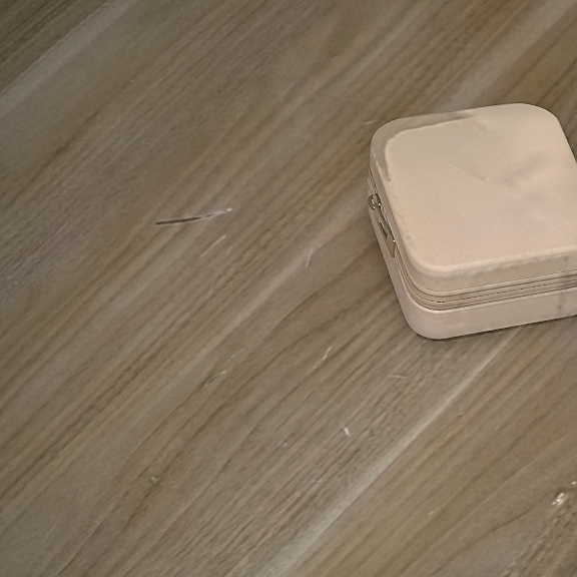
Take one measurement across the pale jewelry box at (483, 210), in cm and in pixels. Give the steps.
Real span ≈ 11.1 cm
Opposite edges: (465, 109), (504, 327)
Span in pixels = sqrt((504 - 465)^2 + (327 - 109)^2) = 221 px
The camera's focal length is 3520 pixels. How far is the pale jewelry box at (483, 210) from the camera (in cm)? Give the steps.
Depth = focal length * real span / span in pixels = 3520 * 11.1 / 221 = 176.8 cm
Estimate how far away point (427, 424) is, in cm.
165.2
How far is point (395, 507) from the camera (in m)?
1.621
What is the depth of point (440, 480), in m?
1.632
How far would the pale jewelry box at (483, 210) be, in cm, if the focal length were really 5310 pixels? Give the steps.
Depth = focal length * real span / span in pixels = 5310 * 11.1 / 221 = 266.7 cm
